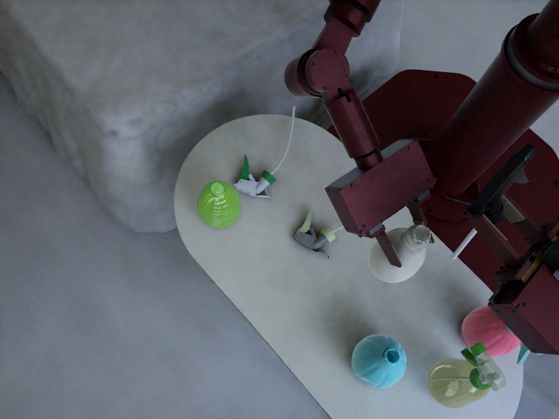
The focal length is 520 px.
> Please determine how far apart the blue plastic bottle at <380, 361> and the translucent yellow bottle at <453, 389> are.
Approximately 5.1 inches.
> will need to grip the blue plastic bottle at <380, 361>, how wide is it
It's about 3.8 inches across.
